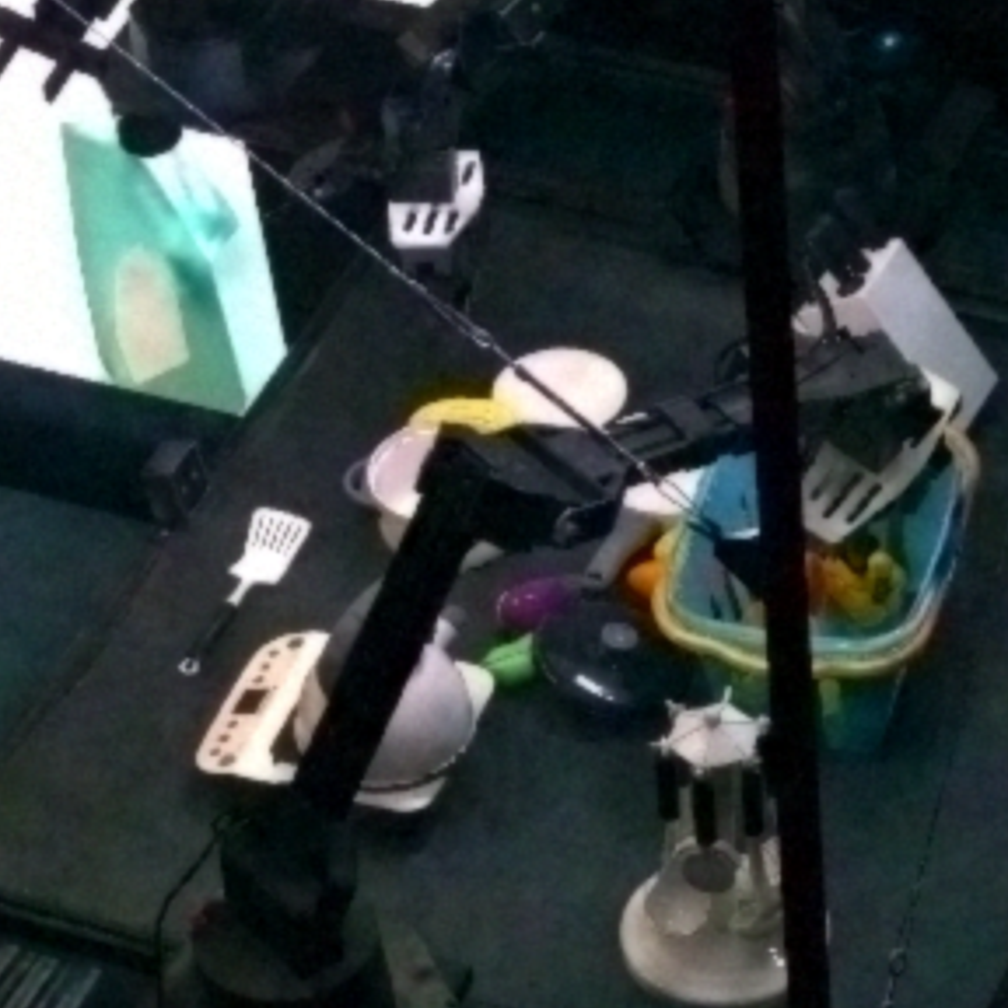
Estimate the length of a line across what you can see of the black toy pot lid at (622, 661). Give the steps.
Actual span: about 11.3 cm
Edges: (532, 661), (688, 661)
Span in pixels = 688 - 532 = 156 px
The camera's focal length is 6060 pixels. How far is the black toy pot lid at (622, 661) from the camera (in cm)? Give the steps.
Depth = focal length * actual span / span in pixels = 6060 * 11.3 / 156 = 439.0 cm
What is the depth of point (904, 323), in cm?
443.4
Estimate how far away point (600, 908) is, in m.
4.118
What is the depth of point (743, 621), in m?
4.265
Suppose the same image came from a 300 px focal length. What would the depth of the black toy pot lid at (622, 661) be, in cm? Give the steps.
Depth = focal length * actual span / span in pixels = 300 * 11.3 / 156 = 21.7 cm
